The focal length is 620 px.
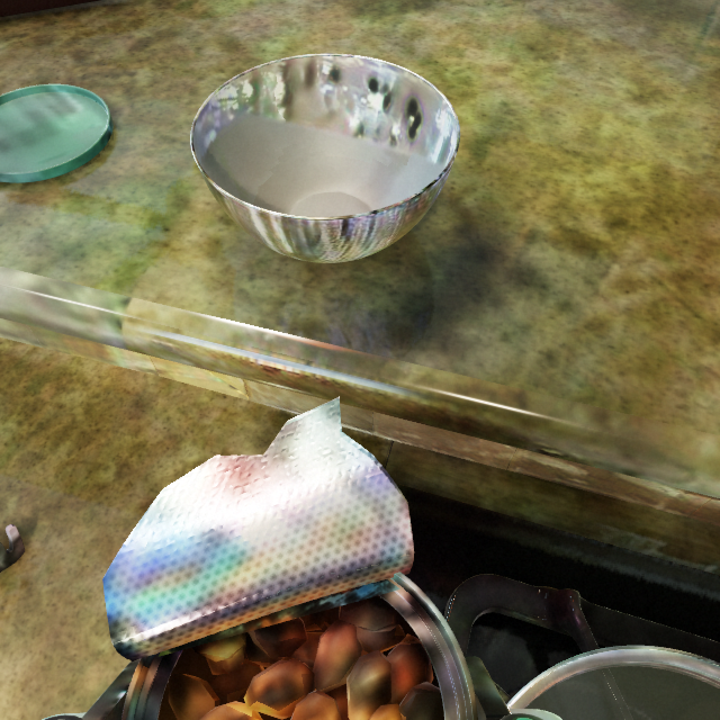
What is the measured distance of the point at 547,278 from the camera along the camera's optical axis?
30.7 centimetres

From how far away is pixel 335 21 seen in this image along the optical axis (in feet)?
1.461

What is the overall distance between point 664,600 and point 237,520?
325 mm

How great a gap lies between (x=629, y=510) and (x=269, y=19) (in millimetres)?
425

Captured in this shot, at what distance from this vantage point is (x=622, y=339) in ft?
0.938

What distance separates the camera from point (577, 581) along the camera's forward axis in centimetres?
38.7

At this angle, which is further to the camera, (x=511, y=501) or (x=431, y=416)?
(x=511, y=501)

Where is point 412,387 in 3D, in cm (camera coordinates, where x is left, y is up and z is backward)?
(-2.3, -1.2, -27.5)

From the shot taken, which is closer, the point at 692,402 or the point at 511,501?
the point at 692,402

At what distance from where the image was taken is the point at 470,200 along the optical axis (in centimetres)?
33.9

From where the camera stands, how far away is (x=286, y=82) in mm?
320

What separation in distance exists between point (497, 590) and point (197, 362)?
21.1cm

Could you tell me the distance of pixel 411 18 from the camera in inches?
17.65

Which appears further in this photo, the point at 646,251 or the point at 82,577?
the point at 82,577

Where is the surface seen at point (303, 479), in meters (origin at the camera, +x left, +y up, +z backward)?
(0.016, -0.033, -0.170)

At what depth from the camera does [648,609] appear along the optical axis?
0.377 metres

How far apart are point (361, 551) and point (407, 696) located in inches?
1.47
